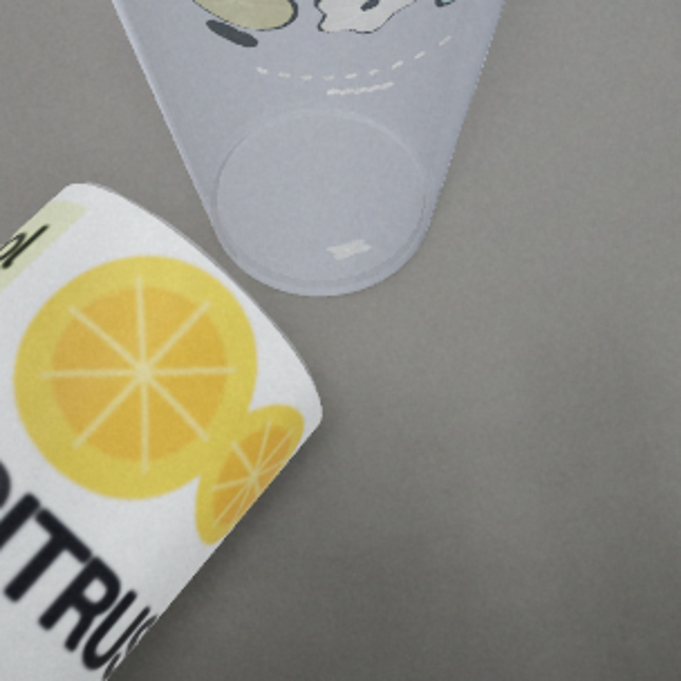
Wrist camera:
Input: Distance, the citrus soda water cup seen at (x=32, y=453) to point (x=110, y=659)?
(A) 29 cm
(B) 14 cm
(C) 4 cm
(D) 7 cm
Output: (C)
Input: how far away is point (x=88, y=610) from the camera in this shot
(A) 15 cm
(B) 7 cm
Output: (A)
Input: what depth is point (x=19, y=621) at
(A) 14 cm
(B) 65 cm
(C) 30 cm
(D) 138 cm
Output: (A)
Input: So how far away from us is point (x=72, y=471) in this picture?
(A) 15 cm
(B) 23 cm
Output: (A)
Input: Say the depth of the citrus soda water cup seen at (x=32, y=453).
(A) 23 cm
(B) 6 cm
(C) 14 cm
(D) 9 cm
Output: (C)
Input: How far apart, point to point, are point (x=153, y=520) and point (x=19, y=621)?
(A) 1 cm
(B) 2 cm
Output: (B)
